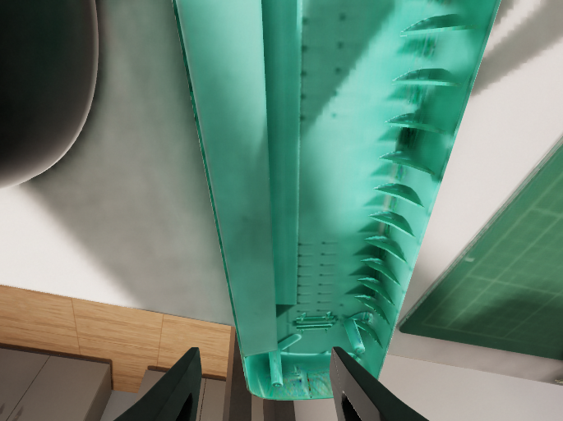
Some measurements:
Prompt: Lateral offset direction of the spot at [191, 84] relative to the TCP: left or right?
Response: That's left.

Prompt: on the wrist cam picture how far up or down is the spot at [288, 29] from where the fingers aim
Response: Approximately 11.7 centimeters up.

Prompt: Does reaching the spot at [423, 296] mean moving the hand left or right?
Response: Going by the photo, right.

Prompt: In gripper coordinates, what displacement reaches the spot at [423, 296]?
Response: Move the gripper 11.3 centimeters to the right, 2.7 centimeters down and 8.2 centimeters forward.

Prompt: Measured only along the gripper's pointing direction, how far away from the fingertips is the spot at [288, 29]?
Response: Approximately 4.8 centimeters.

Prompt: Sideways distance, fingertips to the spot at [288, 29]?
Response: Just about 0.8 centimeters to the right.

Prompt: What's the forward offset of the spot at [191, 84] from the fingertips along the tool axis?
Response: 2.6 centimeters forward.

